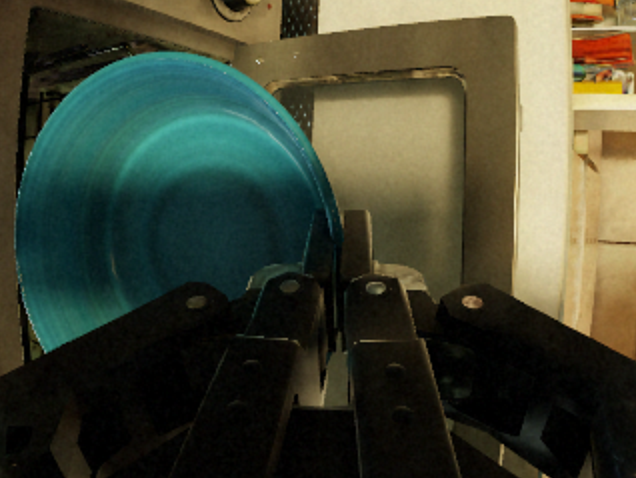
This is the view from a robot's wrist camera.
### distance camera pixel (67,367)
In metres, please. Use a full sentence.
Pixel (67,367) appears at a camera distance of 0.08 meters.

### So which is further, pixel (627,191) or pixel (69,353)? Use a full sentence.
Of pixel (627,191) and pixel (69,353), the one with the larger depth is pixel (627,191).

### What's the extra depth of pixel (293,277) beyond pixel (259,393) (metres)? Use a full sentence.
Pixel (293,277) sits deeper in the scene than pixel (259,393), by 0.03 meters.

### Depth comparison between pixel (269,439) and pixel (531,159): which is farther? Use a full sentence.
Of pixel (269,439) and pixel (531,159), the one with the larger depth is pixel (531,159).

